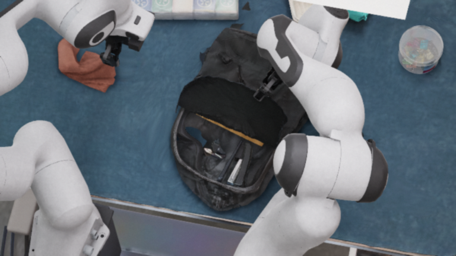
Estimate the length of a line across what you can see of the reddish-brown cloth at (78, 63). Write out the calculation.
Real size ≈ 16.1 cm
Edges: (58, 54), (114, 80)
Size in pixels = √((114 − 58)² + (80 − 54)²) = 62 px
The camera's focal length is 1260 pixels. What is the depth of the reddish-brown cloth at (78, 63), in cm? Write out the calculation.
Depth = focal length × real size / size in pixels = 1260 × 16.1 / 62 = 327.2 cm
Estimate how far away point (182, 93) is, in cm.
302.4
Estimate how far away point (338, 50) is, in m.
2.670
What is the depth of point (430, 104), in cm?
313.2
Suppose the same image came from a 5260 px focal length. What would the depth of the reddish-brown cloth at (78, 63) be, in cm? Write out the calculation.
Depth = focal length × real size / size in pixels = 5260 × 16.1 / 62 = 1365.9 cm
